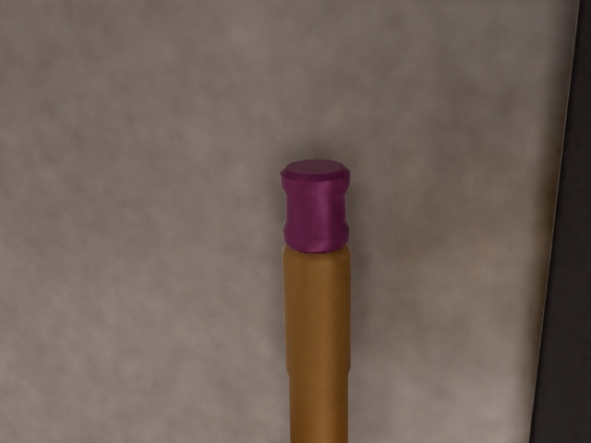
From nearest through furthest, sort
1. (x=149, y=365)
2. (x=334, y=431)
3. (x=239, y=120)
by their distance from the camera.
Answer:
1. (x=334, y=431)
2. (x=239, y=120)
3. (x=149, y=365)

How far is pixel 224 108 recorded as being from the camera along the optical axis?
0.108 metres

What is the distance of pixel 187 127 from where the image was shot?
11.1cm

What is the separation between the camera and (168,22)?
10.6 cm

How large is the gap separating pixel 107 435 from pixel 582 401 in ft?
0.296

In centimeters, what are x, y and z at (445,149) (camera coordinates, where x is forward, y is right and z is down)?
(9.8, 2.1, -1.0)

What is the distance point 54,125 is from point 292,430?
0.068 m

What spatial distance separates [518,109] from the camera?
93 millimetres

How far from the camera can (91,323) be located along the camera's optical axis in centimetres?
13.1

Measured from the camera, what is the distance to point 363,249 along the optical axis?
107 mm

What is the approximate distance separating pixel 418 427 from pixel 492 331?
22 mm

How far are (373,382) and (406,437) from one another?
0.011 meters

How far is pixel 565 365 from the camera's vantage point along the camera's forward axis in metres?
0.098

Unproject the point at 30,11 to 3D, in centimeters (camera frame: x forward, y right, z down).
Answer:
(11.4, -4.4, -3.5)

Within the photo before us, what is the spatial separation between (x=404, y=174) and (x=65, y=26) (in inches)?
2.38

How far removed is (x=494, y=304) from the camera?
103 millimetres

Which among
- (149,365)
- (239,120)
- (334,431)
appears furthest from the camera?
(149,365)

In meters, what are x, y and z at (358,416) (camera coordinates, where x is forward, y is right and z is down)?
(0.117, 0.011, 0.033)

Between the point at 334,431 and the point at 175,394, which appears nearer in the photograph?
the point at 334,431

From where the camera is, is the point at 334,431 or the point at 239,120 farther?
the point at 239,120

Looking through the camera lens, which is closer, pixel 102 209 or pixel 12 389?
pixel 102 209

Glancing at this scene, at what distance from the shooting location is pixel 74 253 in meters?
0.127
